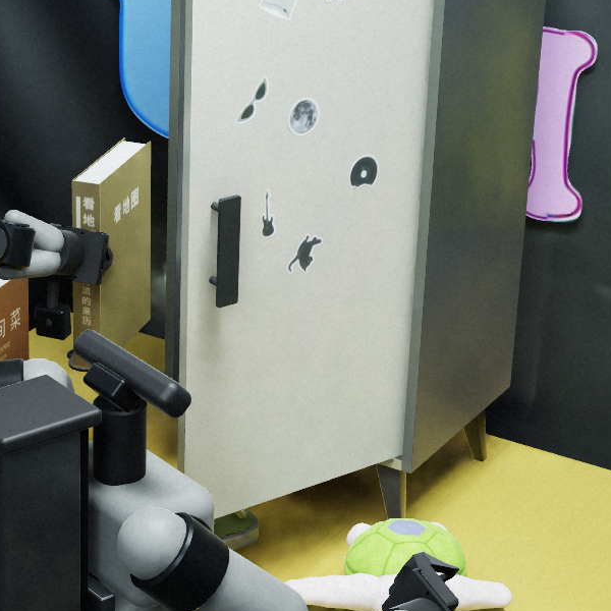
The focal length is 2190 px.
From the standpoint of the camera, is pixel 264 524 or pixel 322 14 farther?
pixel 264 524

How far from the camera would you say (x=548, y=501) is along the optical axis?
10.364 feet

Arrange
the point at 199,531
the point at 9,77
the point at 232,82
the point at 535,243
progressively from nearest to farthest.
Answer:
the point at 199,531
the point at 232,82
the point at 535,243
the point at 9,77

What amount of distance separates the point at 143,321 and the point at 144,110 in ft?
1.857

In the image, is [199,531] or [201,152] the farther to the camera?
[201,152]

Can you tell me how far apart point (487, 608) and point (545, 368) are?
0.670 meters

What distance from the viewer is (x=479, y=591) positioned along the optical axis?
111.14 inches

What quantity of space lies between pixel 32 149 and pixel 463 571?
3.831ft

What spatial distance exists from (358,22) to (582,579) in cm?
83.8

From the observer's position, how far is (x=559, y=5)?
317.9 centimetres

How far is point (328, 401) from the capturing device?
2859mm

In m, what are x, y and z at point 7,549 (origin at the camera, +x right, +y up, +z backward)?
(-0.319, -0.261, -2.344)

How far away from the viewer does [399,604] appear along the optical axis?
229.9 cm

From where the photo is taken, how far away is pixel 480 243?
2.990 metres

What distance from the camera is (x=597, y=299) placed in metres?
3.347

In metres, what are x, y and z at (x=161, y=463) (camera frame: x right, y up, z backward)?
(-0.165, -0.181, -2.503)

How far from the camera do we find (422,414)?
116.41 inches

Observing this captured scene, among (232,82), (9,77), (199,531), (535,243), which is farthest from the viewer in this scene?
(9,77)

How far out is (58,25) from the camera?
3.501 meters

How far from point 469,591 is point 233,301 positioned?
50.5 centimetres

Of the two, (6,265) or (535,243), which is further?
(535,243)

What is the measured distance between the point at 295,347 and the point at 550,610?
49.5 centimetres

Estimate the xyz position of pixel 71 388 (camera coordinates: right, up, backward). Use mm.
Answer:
(-267, -95, -2508)
